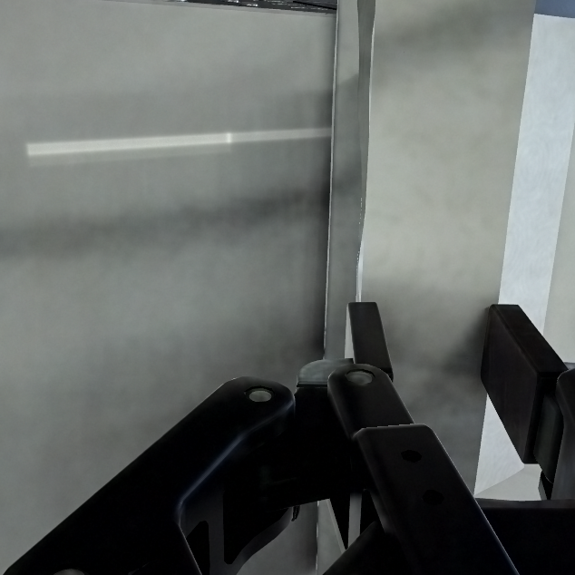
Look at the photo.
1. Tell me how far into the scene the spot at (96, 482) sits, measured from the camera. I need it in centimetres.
25.9 centimetres
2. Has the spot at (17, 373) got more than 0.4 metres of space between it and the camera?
no
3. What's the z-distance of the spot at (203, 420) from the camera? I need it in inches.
4.3 inches
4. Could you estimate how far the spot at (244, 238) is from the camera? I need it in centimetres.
26.8 centimetres
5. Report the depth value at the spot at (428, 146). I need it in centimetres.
15.5 centimetres
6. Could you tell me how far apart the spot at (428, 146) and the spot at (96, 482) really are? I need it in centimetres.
18.3 centimetres
